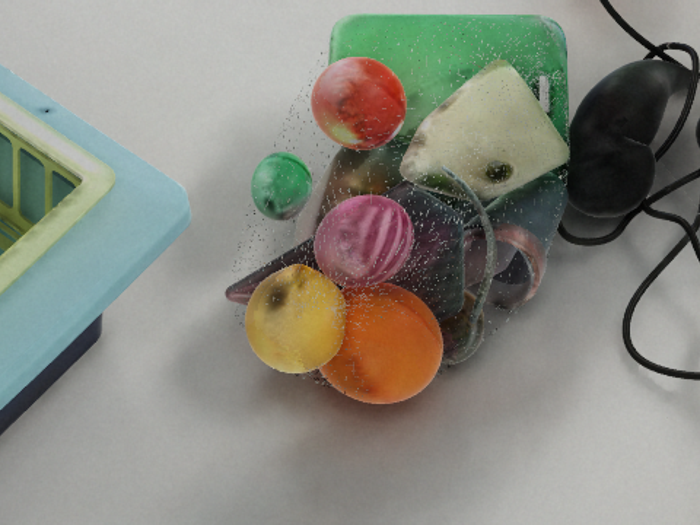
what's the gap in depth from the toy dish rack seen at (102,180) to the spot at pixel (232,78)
174 mm.
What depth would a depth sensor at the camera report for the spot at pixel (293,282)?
896 mm.
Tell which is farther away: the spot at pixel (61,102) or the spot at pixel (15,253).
The spot at pixel (61,102).
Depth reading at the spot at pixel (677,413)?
930 mm.
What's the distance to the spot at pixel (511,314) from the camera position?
965 mm.
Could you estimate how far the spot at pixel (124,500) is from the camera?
907 mm.
